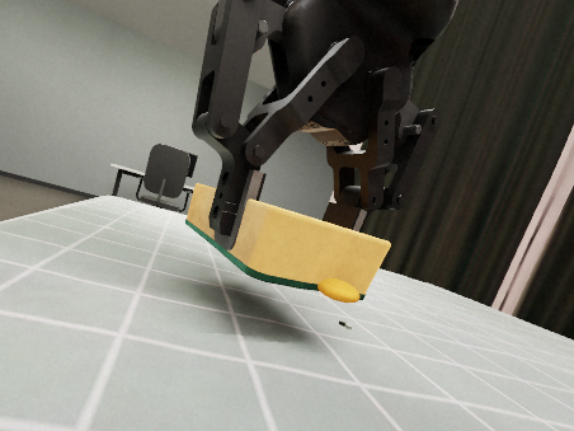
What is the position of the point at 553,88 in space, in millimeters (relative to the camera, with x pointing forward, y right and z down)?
(856, 586, -294)

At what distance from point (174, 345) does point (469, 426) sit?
0.378ft

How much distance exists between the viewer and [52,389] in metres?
0.055

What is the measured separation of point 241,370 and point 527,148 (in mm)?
967

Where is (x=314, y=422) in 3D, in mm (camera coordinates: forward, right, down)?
(87, 5, 63)

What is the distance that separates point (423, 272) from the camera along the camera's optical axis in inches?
35.07

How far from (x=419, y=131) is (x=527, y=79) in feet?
2.918

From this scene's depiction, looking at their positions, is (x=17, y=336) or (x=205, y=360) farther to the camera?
(x=205, y=360)

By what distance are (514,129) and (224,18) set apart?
37.29 inches

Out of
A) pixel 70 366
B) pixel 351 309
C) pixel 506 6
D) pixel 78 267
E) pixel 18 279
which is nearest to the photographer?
pixel 70 366

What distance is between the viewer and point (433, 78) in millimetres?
923

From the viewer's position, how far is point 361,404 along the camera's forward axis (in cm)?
10.8

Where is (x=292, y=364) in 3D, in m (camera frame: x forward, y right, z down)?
(0.115, -0.001, 0.060)

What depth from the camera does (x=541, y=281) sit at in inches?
32.21

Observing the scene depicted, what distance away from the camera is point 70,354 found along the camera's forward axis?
0.221 ft

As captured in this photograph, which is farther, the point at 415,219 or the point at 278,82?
the point at 415,219

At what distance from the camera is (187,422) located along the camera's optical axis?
0.214 feet

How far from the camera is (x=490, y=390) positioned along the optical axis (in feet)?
0.568

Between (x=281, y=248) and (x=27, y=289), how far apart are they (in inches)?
3.94

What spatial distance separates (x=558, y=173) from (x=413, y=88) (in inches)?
15.32

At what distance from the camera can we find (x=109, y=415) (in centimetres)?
5.7

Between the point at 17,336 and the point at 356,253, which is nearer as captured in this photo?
the point at 17,336

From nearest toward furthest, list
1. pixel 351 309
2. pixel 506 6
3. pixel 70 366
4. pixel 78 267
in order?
pixel 70 366 → pixel 78 267 → pixel 351 309 → pixel 506 6
